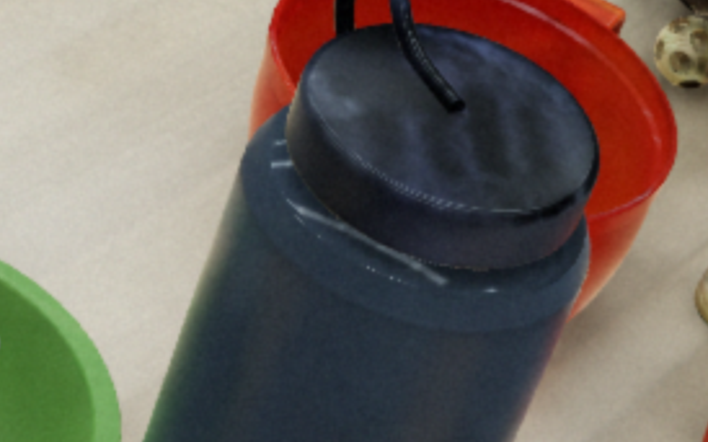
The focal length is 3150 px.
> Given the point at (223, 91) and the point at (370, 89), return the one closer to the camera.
The point at (370, 89)
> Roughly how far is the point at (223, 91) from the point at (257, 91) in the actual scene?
Approx. 9.8 cm
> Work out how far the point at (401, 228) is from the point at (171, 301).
Approx. 28.4 cm
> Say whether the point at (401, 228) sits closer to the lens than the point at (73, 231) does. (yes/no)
Yes
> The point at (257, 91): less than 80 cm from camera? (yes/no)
No
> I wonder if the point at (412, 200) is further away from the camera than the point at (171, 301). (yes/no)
No
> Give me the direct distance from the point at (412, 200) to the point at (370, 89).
Approx. 3.8 cm
